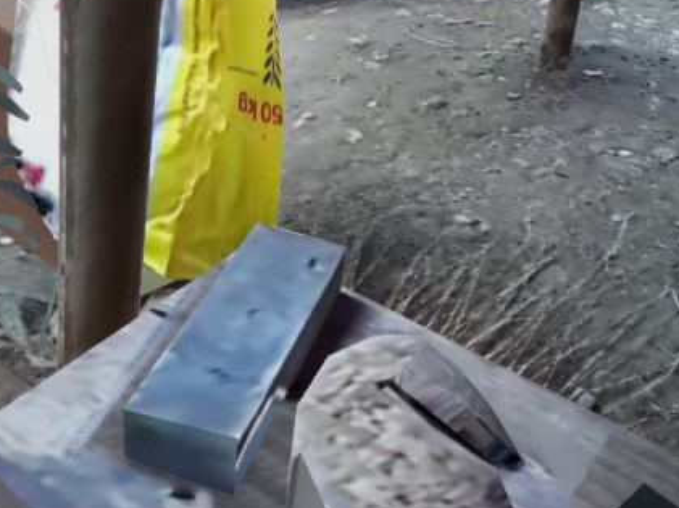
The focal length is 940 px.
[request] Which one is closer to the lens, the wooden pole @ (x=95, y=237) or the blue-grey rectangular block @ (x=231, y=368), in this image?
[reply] the blue-grey rectangular block
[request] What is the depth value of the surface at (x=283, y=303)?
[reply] around 38.0 cm
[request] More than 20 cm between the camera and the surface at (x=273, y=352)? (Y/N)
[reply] Y
